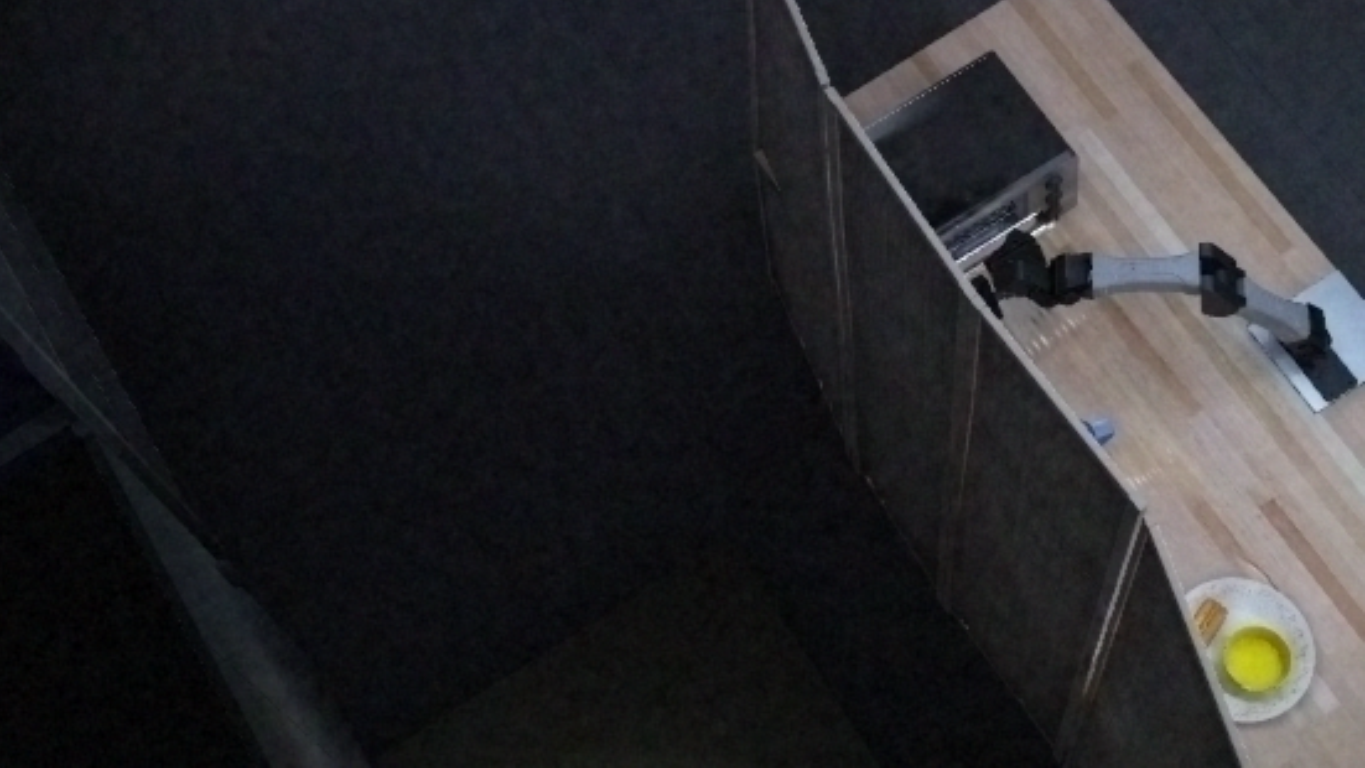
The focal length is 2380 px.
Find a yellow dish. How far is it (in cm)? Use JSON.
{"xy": [1249, 650], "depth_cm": 415.8}
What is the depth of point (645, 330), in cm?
539.1
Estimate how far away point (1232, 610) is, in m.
4.195
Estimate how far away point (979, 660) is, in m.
4.991
